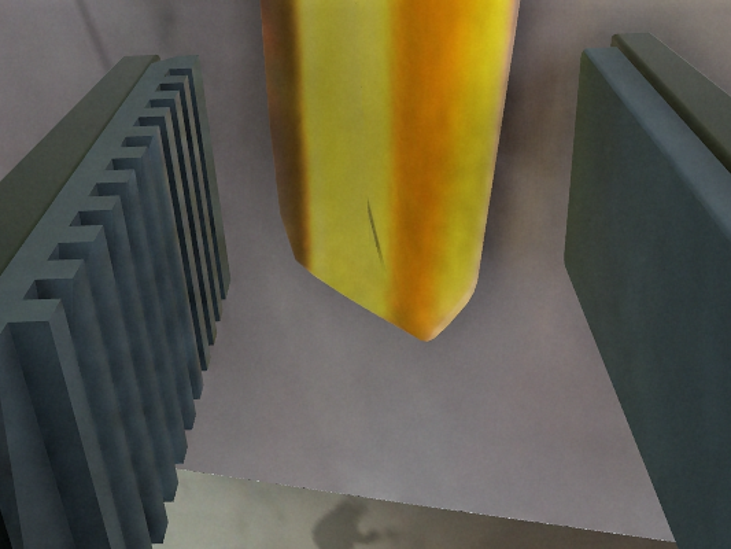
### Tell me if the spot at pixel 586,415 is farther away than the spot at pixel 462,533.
No

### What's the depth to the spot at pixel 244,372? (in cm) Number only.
15.4

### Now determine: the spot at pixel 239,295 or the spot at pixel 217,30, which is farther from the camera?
spot at pixel 239,295

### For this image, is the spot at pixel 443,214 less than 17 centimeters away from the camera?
Yes

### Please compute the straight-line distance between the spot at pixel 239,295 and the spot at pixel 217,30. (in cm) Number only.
4.5

